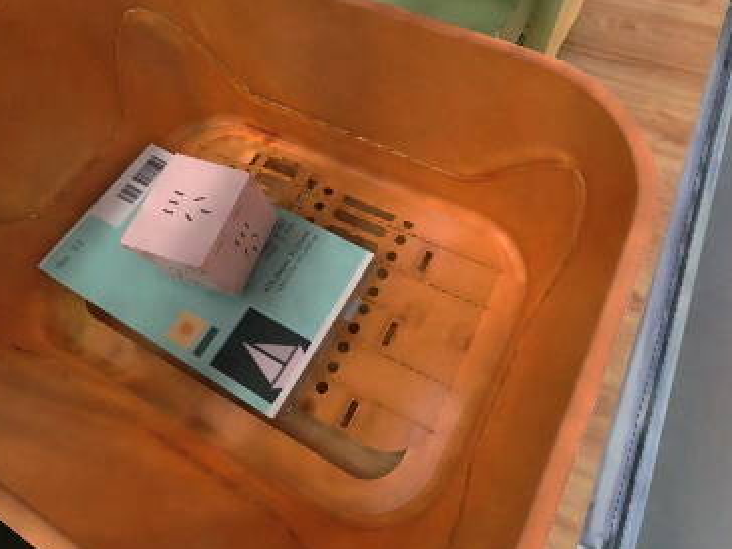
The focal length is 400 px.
The 3D distance between the small pink box at pixel x=196, y=226 and the orange plastic basket at pixel x=451, y=533 comes to 22 cm.
The image puts the small pink box at pixel x=196, y=226 at a depth of 26 cm.
Between the orange plastic basket at pixel x=451, y=533 and the spot at pixel x=596, y=449, the one lying at greater depth is the spot at pixel x=596, y=449.
